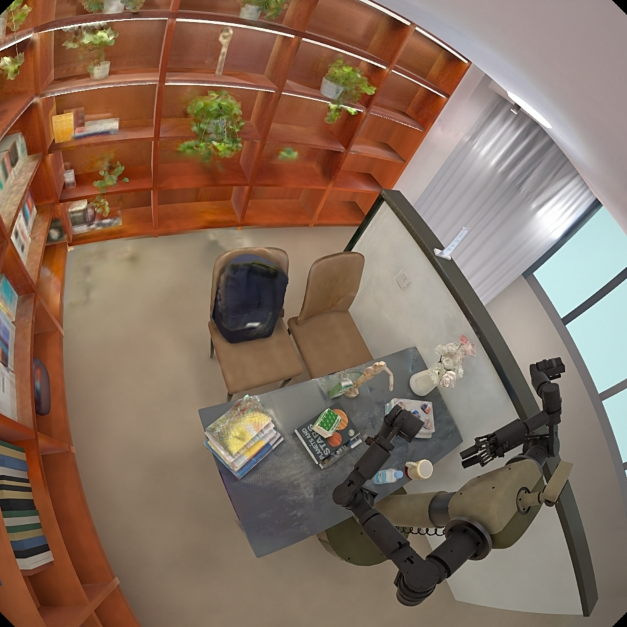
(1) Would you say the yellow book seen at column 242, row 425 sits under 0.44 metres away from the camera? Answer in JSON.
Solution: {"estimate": false}
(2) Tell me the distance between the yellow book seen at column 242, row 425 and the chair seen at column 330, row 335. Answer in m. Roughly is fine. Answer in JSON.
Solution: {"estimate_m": 1.0}
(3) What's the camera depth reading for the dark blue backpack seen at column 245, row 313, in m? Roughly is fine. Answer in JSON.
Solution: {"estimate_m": 1.4}
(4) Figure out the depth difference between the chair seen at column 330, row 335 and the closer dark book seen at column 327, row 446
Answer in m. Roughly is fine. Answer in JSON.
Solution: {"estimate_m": 0.7}
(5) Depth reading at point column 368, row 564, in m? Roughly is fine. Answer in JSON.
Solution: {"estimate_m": 1.2}
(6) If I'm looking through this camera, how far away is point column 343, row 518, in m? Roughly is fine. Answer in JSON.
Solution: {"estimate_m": 1.0}
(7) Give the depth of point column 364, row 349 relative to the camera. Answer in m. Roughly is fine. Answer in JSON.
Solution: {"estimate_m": 1.8}
